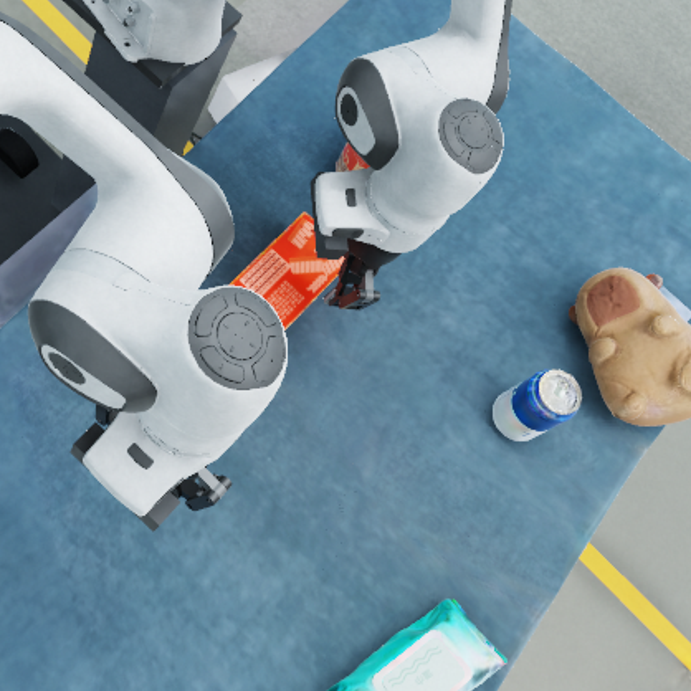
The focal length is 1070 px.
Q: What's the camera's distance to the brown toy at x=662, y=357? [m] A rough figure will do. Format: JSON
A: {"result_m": 1.4}
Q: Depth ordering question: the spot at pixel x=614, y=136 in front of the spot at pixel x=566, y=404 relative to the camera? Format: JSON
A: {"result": false}
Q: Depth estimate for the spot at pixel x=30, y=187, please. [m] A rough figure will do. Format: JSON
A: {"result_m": 2.0}
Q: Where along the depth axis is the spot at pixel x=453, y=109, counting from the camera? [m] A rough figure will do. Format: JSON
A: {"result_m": 1.0}
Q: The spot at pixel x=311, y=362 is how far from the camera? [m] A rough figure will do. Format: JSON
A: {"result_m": 1.3}
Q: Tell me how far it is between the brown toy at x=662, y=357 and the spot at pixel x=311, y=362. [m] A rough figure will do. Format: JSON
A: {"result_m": 0.4}
